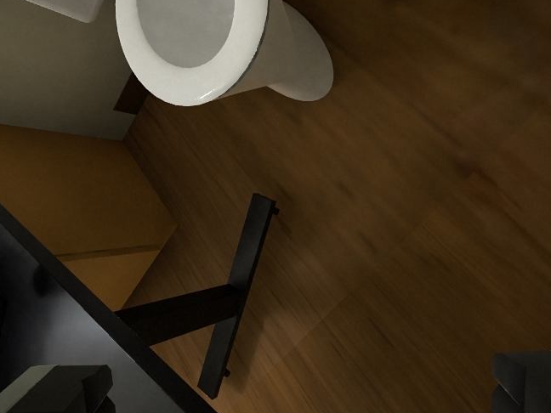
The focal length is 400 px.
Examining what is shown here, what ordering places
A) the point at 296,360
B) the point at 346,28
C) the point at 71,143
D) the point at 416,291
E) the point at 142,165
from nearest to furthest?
the point at 416,291, the point at 346,28, the point at 296,360, the point at 71,143, the point at 142,165

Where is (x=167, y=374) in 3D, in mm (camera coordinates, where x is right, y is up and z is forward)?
(-77, -120, 288)

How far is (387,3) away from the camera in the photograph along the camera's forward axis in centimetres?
92.8

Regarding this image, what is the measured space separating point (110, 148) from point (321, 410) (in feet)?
3.70

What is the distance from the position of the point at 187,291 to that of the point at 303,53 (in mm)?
853

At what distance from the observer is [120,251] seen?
1.13 metres

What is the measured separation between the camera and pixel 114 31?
3.981 ft

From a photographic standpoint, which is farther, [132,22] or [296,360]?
[296,360]

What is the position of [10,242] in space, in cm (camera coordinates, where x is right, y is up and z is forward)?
(-27.3, -3.7, 41.2)

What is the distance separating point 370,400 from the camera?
96.7 cm

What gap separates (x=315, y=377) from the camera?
1055 millimetres

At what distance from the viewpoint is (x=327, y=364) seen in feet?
3.39

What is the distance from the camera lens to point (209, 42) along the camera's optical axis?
3.100 feet

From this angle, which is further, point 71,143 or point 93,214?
point 71,143

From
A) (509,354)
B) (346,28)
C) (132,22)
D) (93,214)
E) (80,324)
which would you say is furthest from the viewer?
(93,214)

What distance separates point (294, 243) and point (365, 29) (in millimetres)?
578

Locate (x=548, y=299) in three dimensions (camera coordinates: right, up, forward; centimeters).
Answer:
(52.0, -17.7, 75.4)

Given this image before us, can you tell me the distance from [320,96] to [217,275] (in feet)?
2.08

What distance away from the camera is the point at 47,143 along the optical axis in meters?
1.28

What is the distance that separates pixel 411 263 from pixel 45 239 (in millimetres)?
895

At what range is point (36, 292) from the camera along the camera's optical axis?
1.244 feet

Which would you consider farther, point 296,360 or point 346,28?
point 296,360

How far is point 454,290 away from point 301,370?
468mm
